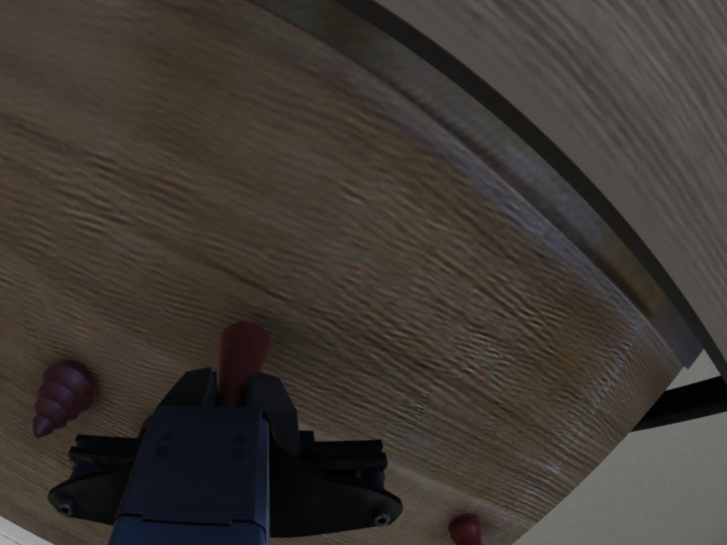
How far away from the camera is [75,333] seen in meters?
0.217

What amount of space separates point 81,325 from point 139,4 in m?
0.170

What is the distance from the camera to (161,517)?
0.067 meters

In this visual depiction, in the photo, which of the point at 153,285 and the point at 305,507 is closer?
the point at 305,507

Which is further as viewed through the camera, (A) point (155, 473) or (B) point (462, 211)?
(B) point (462, 211)

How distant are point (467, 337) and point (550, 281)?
0.058 metres

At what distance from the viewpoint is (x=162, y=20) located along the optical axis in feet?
0.577

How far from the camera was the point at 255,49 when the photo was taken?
18.9cm

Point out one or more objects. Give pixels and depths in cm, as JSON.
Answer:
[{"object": "maroon tree-shaped cone", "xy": [72, 382], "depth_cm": 21.1}]

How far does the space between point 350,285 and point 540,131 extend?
0.154m

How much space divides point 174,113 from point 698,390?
377 millimetres

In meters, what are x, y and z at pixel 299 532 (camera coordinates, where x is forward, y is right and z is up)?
(0.115, -0.016, -0.073)

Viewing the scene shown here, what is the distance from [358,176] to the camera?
215mm

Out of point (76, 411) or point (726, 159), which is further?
point (76, 411)

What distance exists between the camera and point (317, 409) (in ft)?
0.838

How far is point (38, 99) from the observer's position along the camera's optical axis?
0.175 metres

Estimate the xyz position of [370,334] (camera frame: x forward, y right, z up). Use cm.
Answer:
(24.4, 0.4, -3.2)

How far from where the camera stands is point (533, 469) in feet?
0.990
